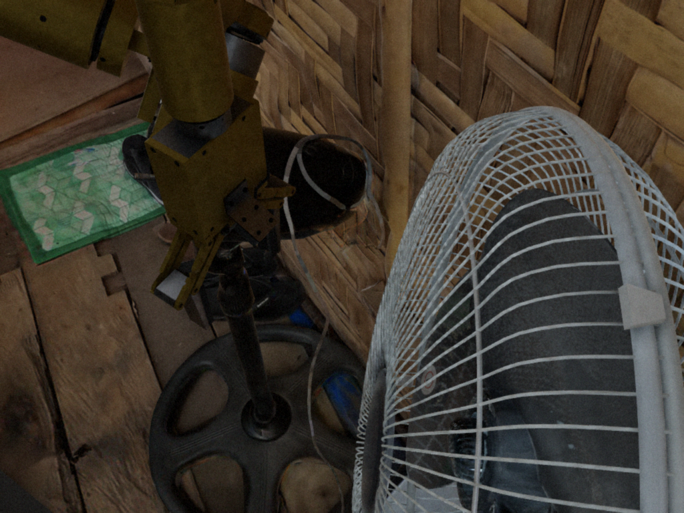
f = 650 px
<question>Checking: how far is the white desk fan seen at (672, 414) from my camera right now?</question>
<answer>approximately 0.24 m</answer>
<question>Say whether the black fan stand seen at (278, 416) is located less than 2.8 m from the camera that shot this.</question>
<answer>yes</answer>
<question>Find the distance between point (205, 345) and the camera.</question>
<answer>approximately 1.55 m</answer>
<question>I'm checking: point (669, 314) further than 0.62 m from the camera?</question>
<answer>no</answer>
